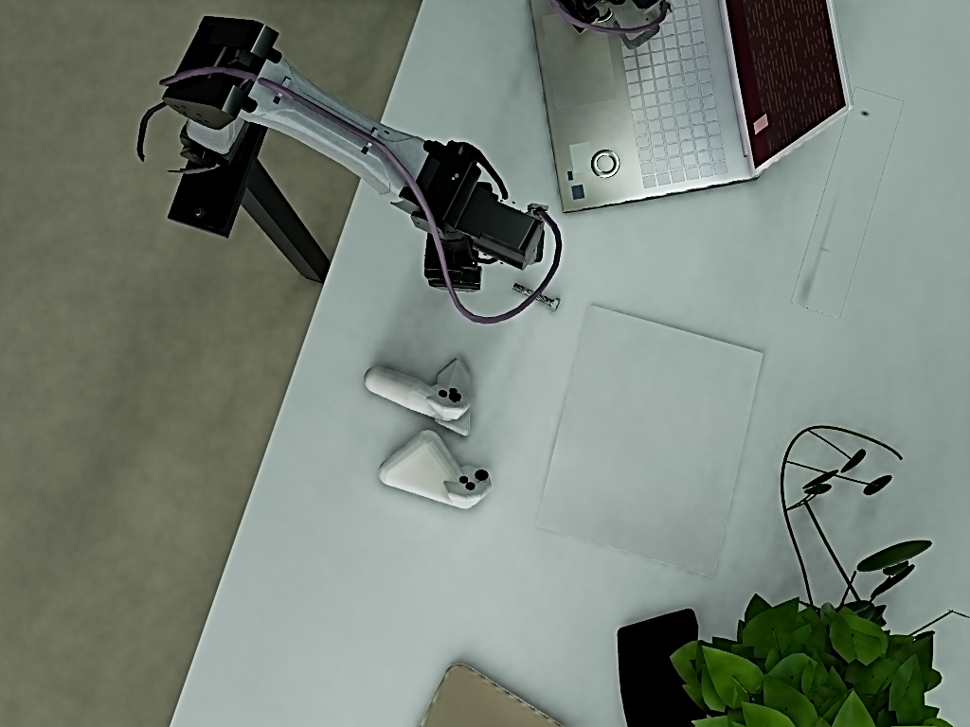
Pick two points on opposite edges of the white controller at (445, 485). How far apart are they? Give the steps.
Physical span: about 11.4 cm
Edge pixels: (398, 449), (472, 506)
Span in pixels = sqrt((472 - 398)^2 + (506 - 449)^2) = 93 px
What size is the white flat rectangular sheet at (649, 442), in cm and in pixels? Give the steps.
Physical span: about 28.6 cm
Edge pixels: (624, 551), (677, 329)
Span in pixels = sqrt((677 - 624)^2 + (551 - 329)^2) = 228 px
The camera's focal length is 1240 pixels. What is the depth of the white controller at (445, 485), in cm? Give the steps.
Depth = focal length * physical span / span in pixels = 1240 * 11.4 / 93 = 152.0 cm
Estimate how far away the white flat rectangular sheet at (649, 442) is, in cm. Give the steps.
Depth = focal length * physical span / span in pixels = 1240 * 28.6 / 228 = 155.5 cm
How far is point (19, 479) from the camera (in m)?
2.31
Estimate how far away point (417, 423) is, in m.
1.56
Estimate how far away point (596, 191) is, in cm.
157.7
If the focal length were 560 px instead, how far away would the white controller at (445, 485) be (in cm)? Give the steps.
Depth = focal length * physical span / span in pixels = 560 * 11.4 / 93 = 68.6 cm
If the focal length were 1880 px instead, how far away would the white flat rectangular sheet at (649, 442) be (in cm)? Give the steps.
Depth = focal length * physical span / span in pixels = 1880 * 28.6 / 228 = 235.8 cm
